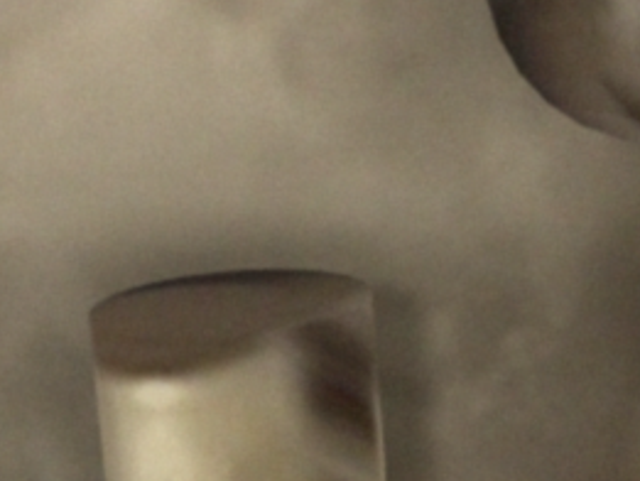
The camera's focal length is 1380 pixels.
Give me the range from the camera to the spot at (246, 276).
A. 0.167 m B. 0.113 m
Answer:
A.
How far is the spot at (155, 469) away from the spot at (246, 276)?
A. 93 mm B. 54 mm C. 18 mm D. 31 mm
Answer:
D.
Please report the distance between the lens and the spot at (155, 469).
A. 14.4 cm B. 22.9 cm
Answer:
A.
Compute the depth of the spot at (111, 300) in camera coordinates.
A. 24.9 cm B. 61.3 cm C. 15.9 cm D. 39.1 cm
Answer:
C.
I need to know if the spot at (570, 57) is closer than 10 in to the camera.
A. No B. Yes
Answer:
B.
